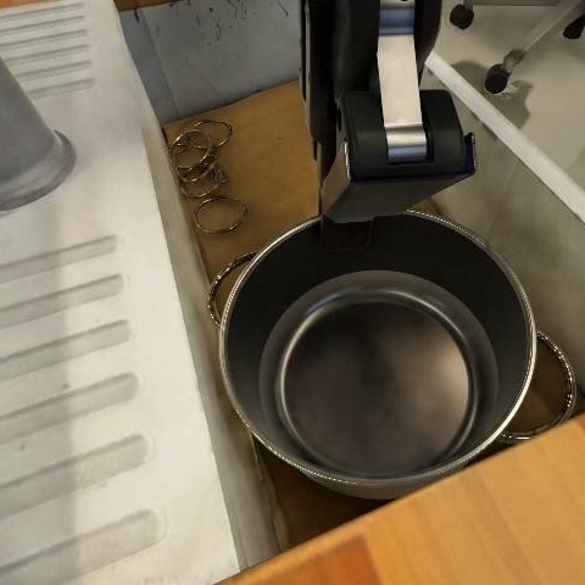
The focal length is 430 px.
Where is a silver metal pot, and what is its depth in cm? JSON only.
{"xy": [317, 389], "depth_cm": 21.1}
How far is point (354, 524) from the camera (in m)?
0.096
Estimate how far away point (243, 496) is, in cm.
14.6
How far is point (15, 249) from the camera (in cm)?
14.5
